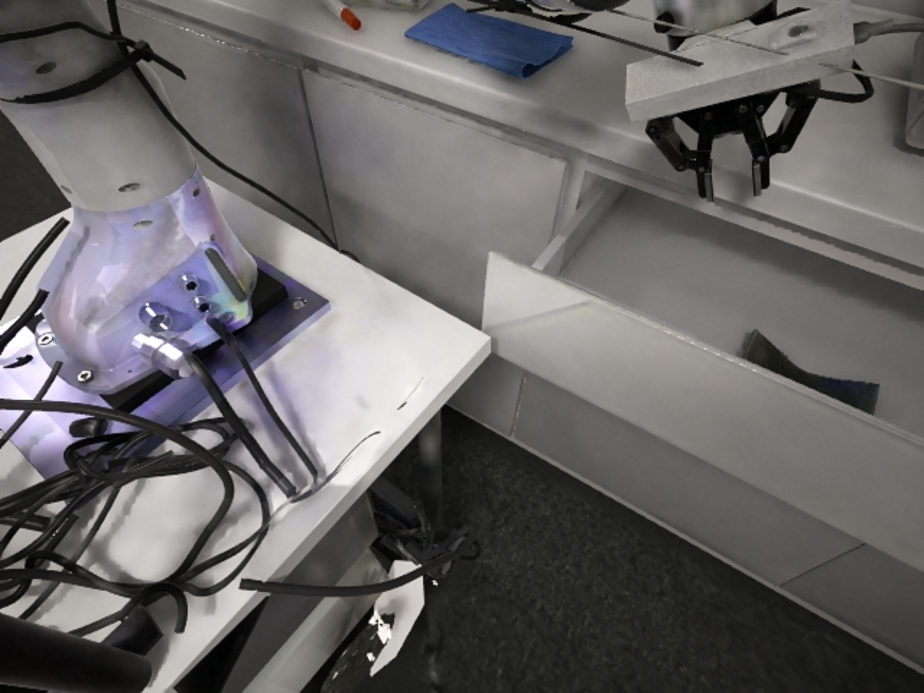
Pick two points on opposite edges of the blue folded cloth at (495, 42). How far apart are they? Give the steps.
Real size ≈ 19.9 cm
Edge pixels: (419, 21), (555, 59)
Size in pixels = √((555 − 419)² + (59 − 21)²) = 141 px
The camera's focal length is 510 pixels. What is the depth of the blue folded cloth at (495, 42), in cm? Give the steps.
Depth = focal length × real size / size in pixels = 510 × 19.9 / 141 = 72.0 cm
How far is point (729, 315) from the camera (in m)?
0.67
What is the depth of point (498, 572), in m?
1.14
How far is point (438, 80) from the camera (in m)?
0.66
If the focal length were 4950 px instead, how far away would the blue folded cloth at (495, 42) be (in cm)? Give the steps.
Depth = focal length × real size / size in pixels = 4950 × 19.9 / 141 = 698.6 cm
